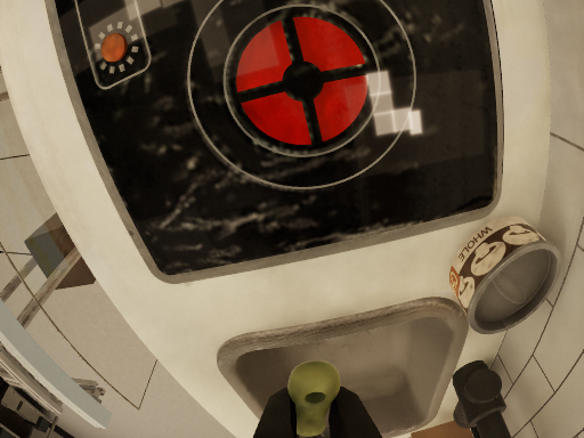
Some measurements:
**Question:** Which object has the greater depth, the can @ (487,282) or the spot at pixel (452,45)?
**Answer:** The can @ (487,282) is the more distant one.

**Question:** Say the depth of the spot at pixel (534,324). (in centimetres) Round it.
**Answer:** Roughly 15 cm.

**Question:** Which of the spot at pixel (294,5) and the spot at pixel (538,176) is the camera farther from?
**Answer:** It would be the spot at pixel (538,176).

**Question:** For this image, determine the depth of the spot at pixel (497,241). (in centimetres) Round it.
**Answer:** Somewhere near 13 cm.

